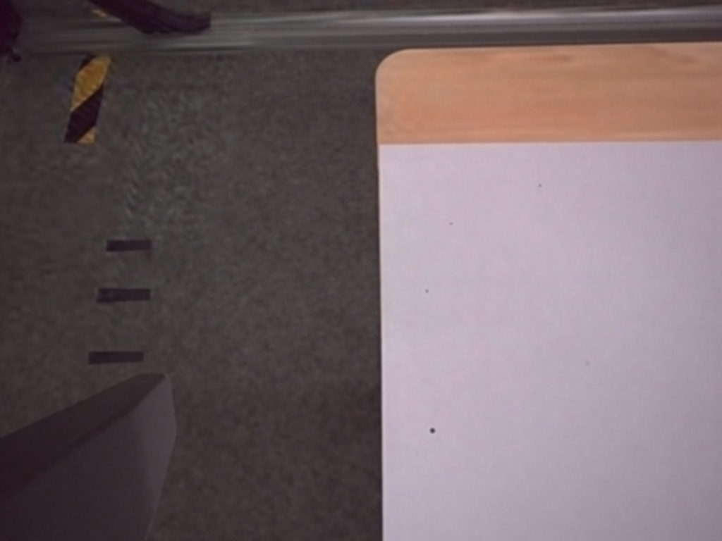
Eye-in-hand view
Question: Say how far the point at 374,6 is from the point at 143,225.
1: 35.2 cm
2: 56.6 cm
Answer: 2

Question: Say how far the point at 353,536 is from the point at 22,180.
1: 74.5 cm
2: 220.2 cm
3: 128.1 cm
4: 378.5 cm
Answer: 1

Question: Say how far the point at 419,214 is from the point at 496,497.
1: 7.5 cm
2: 16.1 cm
Answer: 2

Question: what depth is the point at 353,536 at
1: 248.3 cm
2: 59.7 cm
3: 154.4 cm
4: 96.0 cm
Answer: 4

